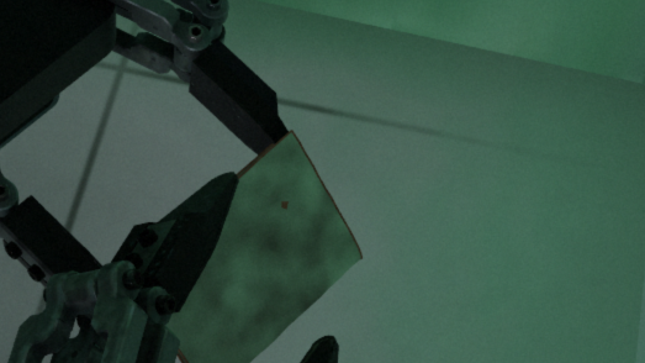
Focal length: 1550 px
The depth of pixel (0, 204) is 46.0 centimetres.
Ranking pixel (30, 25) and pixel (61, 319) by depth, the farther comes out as pixel (30, 25).
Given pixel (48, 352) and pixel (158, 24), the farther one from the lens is pixel (158, 24).
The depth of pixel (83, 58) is 49.7 centimetres.
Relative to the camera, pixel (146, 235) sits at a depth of 40.7 centimetres.
